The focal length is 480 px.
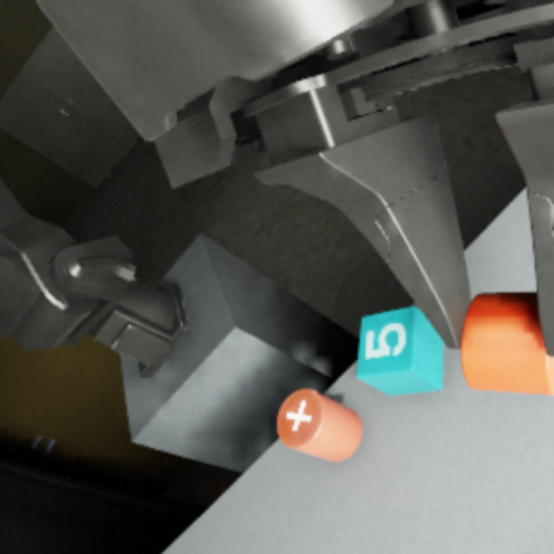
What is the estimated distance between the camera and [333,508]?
212 mm

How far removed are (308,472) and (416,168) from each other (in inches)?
6.65

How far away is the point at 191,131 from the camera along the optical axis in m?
0.136

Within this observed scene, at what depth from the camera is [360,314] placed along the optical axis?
95.1 centimetres

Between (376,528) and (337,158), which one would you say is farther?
(376,528)

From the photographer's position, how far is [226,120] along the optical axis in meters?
0.130

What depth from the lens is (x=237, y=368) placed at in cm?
36.3

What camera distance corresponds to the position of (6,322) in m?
0.311

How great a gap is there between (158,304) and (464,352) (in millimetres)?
288

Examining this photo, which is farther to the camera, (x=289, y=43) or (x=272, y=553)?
(x=272, y=553)

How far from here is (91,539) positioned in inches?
29.71

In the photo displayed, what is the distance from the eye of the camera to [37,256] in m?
0.300

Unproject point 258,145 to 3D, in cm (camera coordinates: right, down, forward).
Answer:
(-0.8, -5.1, 18.0)

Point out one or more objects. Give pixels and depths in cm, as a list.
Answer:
- teal cube [412, 343]: 19.2 cm
- red cylinder block [495, 358]: 12.7 cm

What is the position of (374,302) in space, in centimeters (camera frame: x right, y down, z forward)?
(19.4, 5.1, 94.1)

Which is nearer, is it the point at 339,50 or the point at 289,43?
the point at 289,43

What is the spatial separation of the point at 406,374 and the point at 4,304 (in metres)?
0.276

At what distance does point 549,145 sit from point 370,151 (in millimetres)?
51
